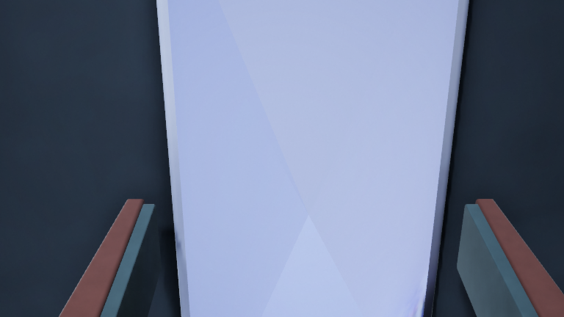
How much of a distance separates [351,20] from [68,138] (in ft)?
0.265

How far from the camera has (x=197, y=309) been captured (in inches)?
7.46

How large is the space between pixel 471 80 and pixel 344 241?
53mm

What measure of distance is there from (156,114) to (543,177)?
0.345 ft

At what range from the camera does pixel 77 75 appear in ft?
0.558

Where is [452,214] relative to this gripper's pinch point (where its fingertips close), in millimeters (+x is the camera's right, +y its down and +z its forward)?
(40, 1, 4)

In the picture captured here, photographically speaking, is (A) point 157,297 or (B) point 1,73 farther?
(A) point 157,297

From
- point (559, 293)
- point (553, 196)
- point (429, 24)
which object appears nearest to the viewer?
point (559, 293)

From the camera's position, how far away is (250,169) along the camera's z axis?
6.72 inches

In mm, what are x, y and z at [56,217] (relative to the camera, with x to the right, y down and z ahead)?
(-63, 17, 188)

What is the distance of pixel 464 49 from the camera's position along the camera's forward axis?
16.7 cm

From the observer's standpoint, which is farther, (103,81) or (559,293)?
(103,81)

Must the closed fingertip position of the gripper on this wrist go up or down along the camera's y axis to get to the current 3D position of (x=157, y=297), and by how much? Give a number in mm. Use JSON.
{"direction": "down", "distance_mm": 27}

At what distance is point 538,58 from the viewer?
0.549 feet

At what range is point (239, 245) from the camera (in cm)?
18.0

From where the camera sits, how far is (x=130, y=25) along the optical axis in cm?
16.5

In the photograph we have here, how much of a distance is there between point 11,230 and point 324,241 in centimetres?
8.9

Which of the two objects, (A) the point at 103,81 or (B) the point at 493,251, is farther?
(A) the point at 103,81

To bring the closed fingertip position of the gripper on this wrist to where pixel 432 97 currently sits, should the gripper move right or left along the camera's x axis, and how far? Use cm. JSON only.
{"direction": "right", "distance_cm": 2.9}

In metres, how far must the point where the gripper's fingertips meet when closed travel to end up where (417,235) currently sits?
0.030

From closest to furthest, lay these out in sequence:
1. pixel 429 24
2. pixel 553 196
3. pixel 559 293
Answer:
pixel 559 293 < pixel 429 24 < pixel 553 196

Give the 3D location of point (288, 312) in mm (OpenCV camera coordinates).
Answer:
(2, 44, 190)

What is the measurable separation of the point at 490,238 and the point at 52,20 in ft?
0.383

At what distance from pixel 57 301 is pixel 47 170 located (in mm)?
44

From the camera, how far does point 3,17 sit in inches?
6.45

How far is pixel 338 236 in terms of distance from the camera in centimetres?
17.9

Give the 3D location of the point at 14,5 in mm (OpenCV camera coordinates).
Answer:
(-65, -37, 163)
